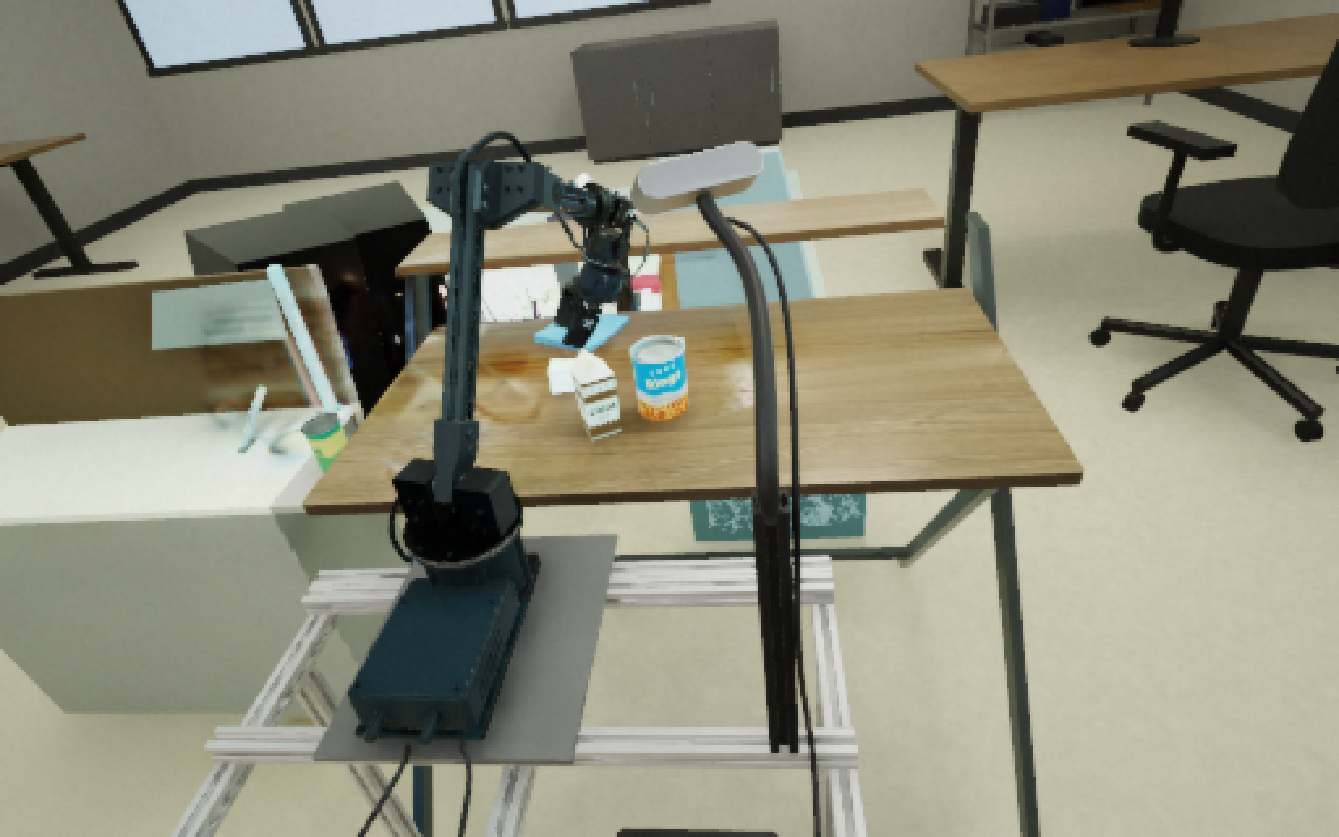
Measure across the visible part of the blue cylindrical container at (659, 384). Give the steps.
Actual span ~ 10.5 cm
Edges: (656, 335), (662, 420)
Apparent span = sqrt((662 - 656)**2 + (420 - 335)**2) = 85 px
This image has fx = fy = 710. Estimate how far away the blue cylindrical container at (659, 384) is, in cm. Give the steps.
Distance from the camera = focal length * actual span / apparent span = 710 * 10.5 / 85 = 87.7 cm
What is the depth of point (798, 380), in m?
0.898
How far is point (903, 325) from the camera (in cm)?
98.3
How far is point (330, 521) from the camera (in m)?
1.274
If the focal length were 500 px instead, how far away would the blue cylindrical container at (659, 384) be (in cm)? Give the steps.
Distance from the camera = focal length * actual span / apparent span = 500 * 10.5 / 85 = 61.8 cm
